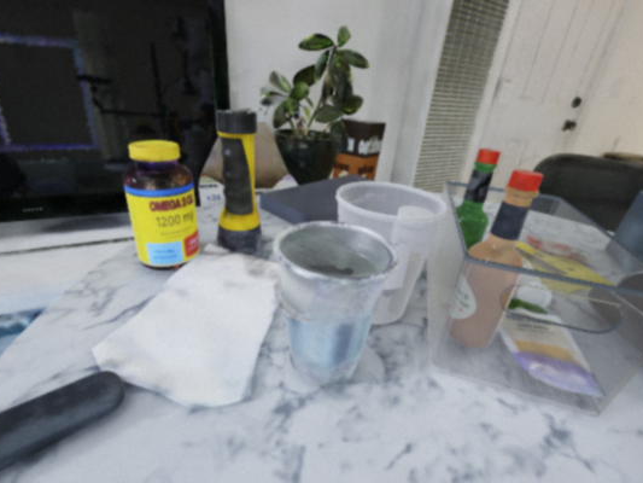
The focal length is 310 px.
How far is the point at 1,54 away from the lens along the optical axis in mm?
613

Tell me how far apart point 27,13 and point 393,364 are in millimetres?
933

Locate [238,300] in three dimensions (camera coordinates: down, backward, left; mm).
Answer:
(70, -373, 101)

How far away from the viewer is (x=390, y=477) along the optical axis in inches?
8.67

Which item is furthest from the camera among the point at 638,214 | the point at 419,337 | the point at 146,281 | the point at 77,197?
the point at 77,197

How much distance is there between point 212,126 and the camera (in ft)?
2.788

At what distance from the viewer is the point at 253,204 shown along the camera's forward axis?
457 mm

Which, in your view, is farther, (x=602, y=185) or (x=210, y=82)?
(x=602, y=185)

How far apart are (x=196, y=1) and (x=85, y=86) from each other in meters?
0.327

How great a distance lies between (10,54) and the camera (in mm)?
619

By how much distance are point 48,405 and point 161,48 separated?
800mm

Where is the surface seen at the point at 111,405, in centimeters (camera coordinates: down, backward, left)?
(12.5, -23.3, 16.0)

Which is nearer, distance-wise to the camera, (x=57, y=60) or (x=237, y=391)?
(x=237, y=391)

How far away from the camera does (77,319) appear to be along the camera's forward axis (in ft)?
1.055

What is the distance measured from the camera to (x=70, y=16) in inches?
25.33

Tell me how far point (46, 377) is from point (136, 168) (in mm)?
233

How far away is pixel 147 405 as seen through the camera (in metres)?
0.247
